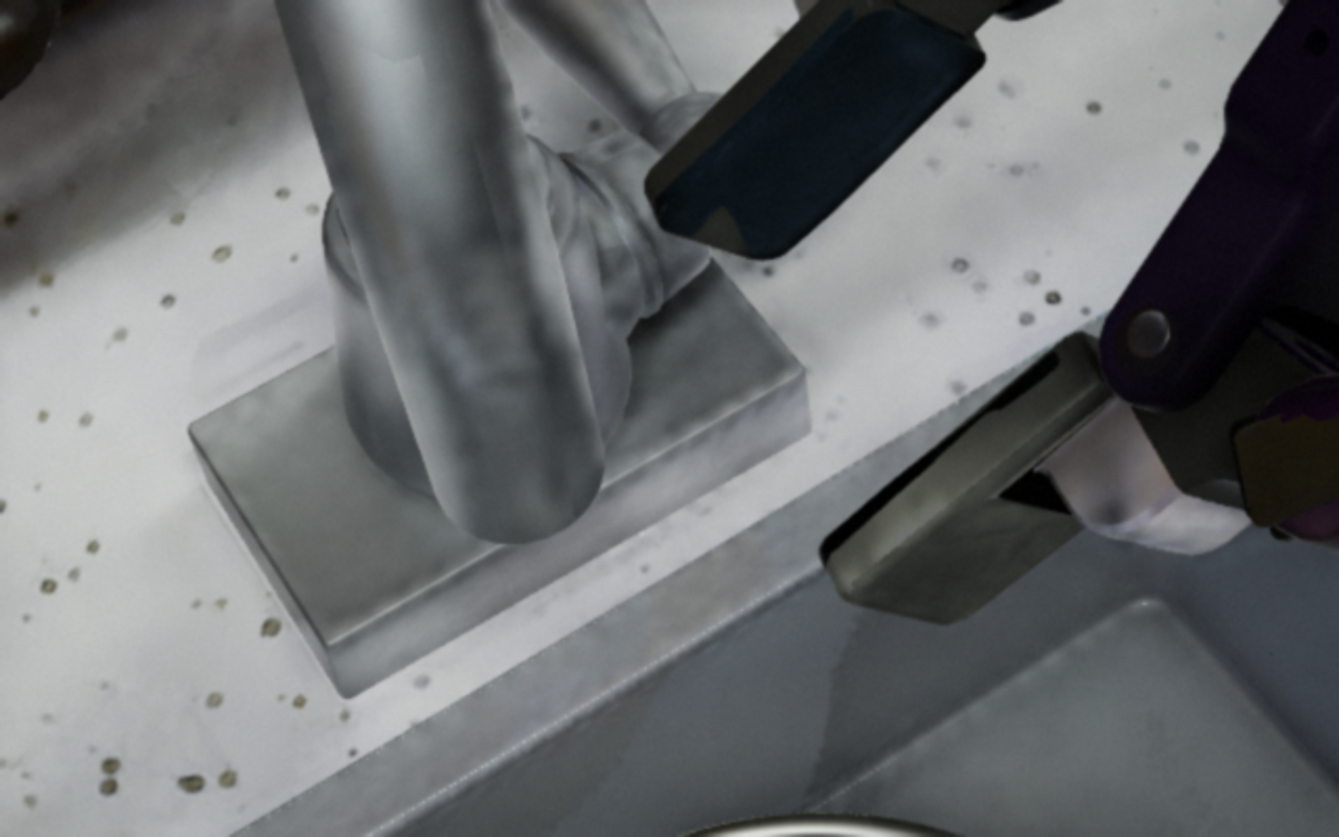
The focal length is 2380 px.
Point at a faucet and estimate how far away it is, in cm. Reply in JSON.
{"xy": [459, 195], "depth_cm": 21.7}
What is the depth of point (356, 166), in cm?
21.6
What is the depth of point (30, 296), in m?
0.429
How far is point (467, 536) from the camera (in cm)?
37.7
